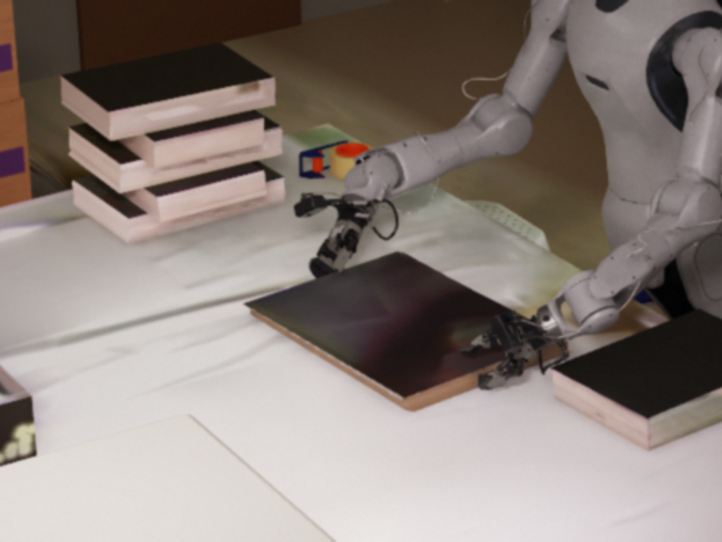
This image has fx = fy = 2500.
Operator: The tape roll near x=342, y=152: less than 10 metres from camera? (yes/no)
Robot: yes
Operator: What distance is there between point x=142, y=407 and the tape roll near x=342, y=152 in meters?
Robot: 1.14 metres
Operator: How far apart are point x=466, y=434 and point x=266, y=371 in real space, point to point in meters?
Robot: 0.45 metres
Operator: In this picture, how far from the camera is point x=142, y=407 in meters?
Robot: 4.56 metres
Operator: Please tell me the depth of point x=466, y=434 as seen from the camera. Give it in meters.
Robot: 4.45 metres
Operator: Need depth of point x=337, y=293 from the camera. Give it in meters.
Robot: 4.90 metres
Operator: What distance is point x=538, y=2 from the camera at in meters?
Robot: 5.12 metres
